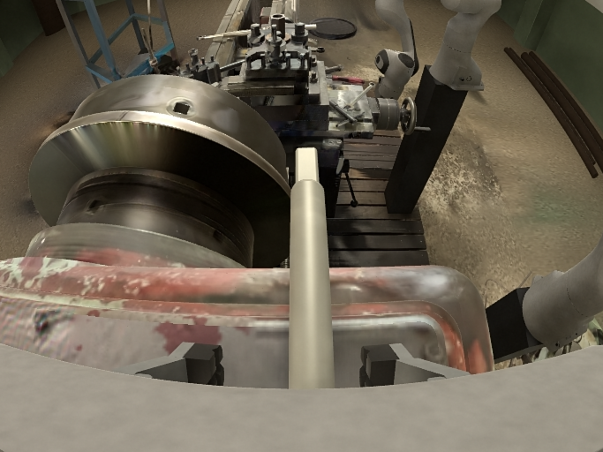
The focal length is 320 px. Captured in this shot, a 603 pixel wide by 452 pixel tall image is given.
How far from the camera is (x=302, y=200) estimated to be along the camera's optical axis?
155mm

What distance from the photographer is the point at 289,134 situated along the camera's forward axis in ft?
2.844

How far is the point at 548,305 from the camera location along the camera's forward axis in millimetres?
510

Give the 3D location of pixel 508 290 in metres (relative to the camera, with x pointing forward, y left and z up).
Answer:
(1.523, -1.155, -0.355)

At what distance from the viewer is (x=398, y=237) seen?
1.660 m

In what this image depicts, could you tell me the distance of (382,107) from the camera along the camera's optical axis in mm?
883

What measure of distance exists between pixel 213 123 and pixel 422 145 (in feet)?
3.786

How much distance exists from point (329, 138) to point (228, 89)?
1.131 ft

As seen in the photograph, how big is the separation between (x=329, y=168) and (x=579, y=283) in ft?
2.345

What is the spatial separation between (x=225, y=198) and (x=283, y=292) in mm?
217

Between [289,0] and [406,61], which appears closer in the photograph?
[406,61]

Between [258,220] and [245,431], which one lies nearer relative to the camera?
[245,431]

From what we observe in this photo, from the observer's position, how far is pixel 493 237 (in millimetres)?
1709

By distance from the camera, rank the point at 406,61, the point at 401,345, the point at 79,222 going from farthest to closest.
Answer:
the point at 406,61 → the point at 79,222 → the point at 401,345

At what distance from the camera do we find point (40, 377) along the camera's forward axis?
0.050 m

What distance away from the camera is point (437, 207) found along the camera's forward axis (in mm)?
1813

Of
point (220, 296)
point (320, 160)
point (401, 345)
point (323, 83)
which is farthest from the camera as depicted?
point (320, 160)

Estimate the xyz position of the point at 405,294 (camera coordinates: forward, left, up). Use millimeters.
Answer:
(178, -60, -39)

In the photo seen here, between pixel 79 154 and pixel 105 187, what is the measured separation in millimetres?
53

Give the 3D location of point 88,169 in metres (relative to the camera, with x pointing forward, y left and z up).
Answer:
(0.311, 0.244, 0.067)

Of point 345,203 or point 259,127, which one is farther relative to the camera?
point 345,203

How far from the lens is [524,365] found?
6.1cm

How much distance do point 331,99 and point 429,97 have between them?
440 millimetres
